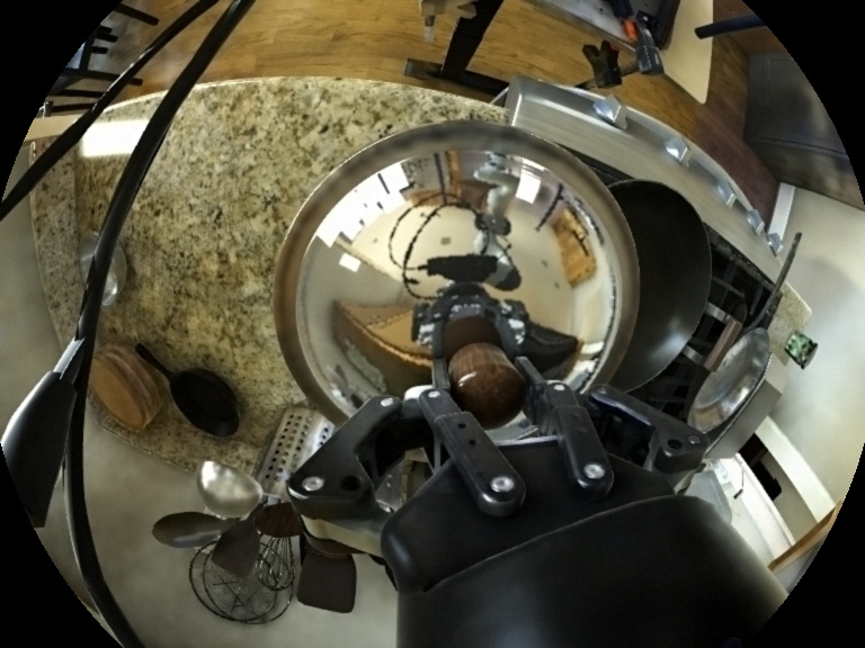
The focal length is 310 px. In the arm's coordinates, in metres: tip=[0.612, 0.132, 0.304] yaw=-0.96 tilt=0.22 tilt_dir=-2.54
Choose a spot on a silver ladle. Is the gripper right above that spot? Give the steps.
Silver ladle: at (229, 482)
Spot straight below the gripper: (447, 257)
Gap right in the picture ≈ -0.235 m
Gap up in the picture ≈ -0.154 m
Picture right, in the arm's axes = (cos(yaw), sin(yaw)) = (cos(-0.96), sin(-0.96)) = (0.574, -0.819)
Picture up, in the arm's axes = (-sin(yaw), cos(yaw)) = (0.819, 0.574)
Move = gap right × picture right + gap up × picture up = -0.235 × (0.574, -0.819) + (-0.154) × (0.819, 0.574) = (-0.261, 0.104) m
New position = tip + move = (0.612, 0.132) + (-0.261, 0.104) = (0.351, 0.236) m
Length of the move = √((-0.261)² + 0.104²) = 0.281 m
Lined up (within 0.02 m)? 0.281 ≥ 0.02, so no
